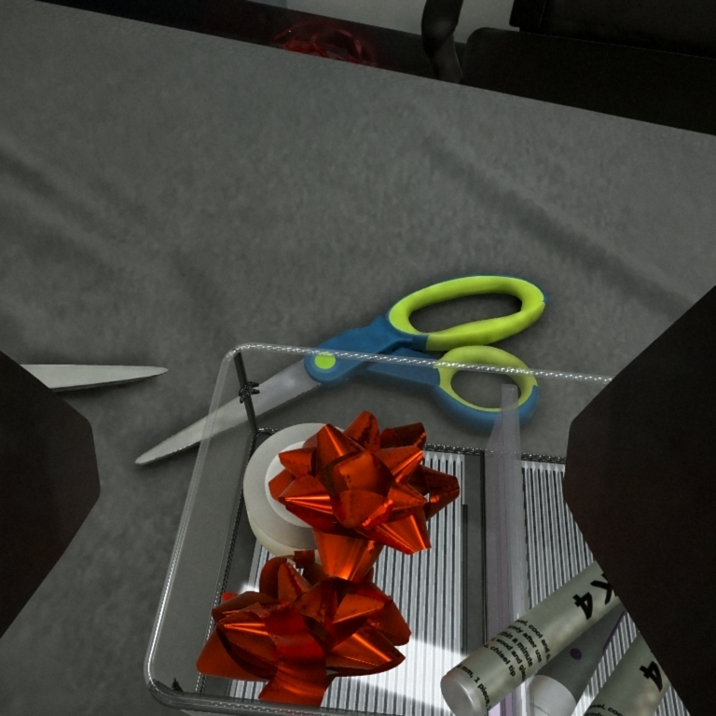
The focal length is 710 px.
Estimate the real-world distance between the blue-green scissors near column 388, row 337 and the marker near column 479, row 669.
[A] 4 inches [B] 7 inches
B
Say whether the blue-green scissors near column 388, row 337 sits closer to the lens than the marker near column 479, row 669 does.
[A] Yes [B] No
B
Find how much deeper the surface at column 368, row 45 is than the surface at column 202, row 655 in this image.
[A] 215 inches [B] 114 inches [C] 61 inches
C
